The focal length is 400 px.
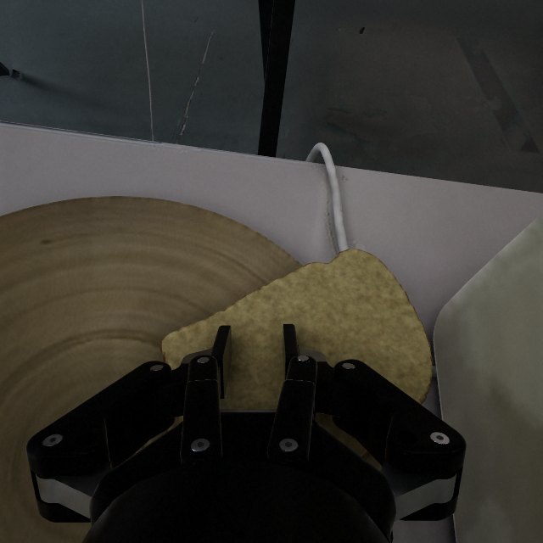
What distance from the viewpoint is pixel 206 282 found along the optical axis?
0.259 metres

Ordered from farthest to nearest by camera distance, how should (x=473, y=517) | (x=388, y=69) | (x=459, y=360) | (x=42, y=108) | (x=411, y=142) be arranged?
1. (x=388, y=69)
2. (x=411, y=142)
3. (x=42, y=108)
4. (x=459, y=360)
5. (x=473, y=517)

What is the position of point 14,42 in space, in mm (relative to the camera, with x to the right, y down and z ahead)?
(-1002, -892, 1553)

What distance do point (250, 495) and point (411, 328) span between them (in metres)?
0.171

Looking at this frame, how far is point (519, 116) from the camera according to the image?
173.4cm

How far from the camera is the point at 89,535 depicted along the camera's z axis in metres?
0.081

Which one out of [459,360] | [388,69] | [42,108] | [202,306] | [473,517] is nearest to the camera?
[473,517]

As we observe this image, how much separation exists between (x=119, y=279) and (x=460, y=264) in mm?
253

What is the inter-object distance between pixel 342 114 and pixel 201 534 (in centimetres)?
168.4

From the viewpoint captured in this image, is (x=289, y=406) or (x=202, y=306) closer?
(x=289, y=406)

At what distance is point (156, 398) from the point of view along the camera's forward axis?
0.161m

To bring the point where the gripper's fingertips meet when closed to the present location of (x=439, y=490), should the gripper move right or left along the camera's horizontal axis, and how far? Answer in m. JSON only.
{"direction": "right", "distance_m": 0.059}

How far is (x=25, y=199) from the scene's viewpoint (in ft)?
0.960

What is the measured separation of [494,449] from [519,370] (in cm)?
4.0

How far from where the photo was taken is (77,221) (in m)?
0.262

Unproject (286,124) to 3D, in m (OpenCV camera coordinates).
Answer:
(0.056, -0.557, 1.507)

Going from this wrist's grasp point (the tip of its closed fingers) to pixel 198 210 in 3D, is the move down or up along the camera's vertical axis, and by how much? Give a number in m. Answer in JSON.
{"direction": "up", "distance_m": 0.080}

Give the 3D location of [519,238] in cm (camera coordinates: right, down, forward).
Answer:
(12.4, -1.6, 19.9)

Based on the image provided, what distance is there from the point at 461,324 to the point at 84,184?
28.3cm

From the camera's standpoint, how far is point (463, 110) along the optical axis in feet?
5.588

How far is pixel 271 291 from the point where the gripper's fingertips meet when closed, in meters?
0.033

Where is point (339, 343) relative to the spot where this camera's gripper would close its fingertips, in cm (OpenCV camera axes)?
(4.5, 0.1, 0.2)

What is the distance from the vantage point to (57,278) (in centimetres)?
24.8

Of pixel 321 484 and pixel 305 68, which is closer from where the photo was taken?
pixel 321 484

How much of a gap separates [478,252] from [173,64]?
5.338 feet

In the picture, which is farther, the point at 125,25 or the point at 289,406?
the point at 125,25

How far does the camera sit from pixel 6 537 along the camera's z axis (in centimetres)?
18.5
